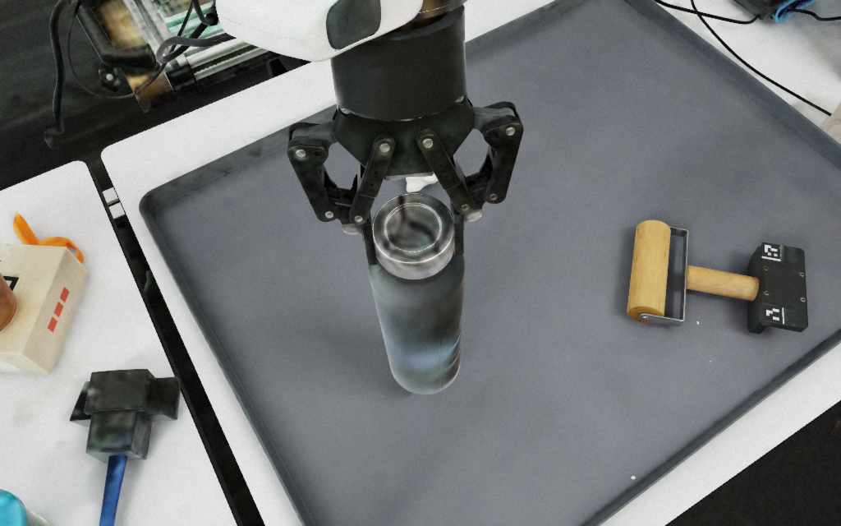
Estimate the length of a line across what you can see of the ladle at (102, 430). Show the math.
Physical size: about 8.8 cm
Edge pixels: (72, 412), (146, 457)
Size in the image = sqrt((146 - 72)^2 + (457 - 412)^2) = 87 px
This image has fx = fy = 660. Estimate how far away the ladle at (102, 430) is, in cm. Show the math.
Distance = focal length * physical size / size in the image = 660 * 8.8 / 87 = 66.8 cm
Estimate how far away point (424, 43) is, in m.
0.326
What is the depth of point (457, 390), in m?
0.710
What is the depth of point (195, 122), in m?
0.923
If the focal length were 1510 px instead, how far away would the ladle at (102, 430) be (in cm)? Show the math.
Distance = focal length * physical size / size in the image = 1510 * 8.8 / 87 = 152.7 cm
